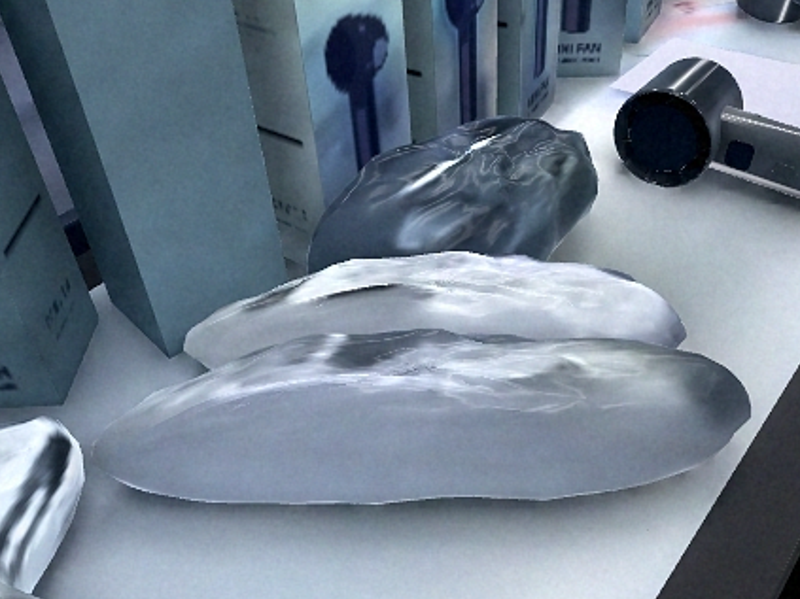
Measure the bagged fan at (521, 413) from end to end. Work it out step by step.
Actual span ≈ 23.7 cm
Opposite edges: (108, 423), (750, 408)
Span in pixels = √((750 - 108)² + (423 - 408)²) = 642 px
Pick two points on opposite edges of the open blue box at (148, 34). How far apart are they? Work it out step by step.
Actual span ≈ 9.1 cm
Opposite edges: (26, 82), (232, 3)
Span in pixels = √((232 - 26)² + (82 - 3)²) = 221 px
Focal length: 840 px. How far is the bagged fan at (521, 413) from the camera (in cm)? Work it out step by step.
Depth = focal length · actual span / span in pixels = 840 · 23.7 / 642 = 31.0 cm
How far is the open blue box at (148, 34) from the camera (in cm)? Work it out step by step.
Depth = focal length · actual span / span in pixels = 840 · 9.1 / 221 = 34.6 cm
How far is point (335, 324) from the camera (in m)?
0.352
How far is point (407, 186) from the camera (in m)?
0.391
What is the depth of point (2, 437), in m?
0.297
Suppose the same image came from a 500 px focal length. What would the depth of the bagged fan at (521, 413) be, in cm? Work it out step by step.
Depth = focal length · actual span / span in pixels = 500 · 23.7 / 642 = 18.5 cm
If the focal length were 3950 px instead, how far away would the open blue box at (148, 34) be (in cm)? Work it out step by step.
Depth = focal length · actual span / span in pixels = 3950 · 9.1 / 221 = 162.6 cm
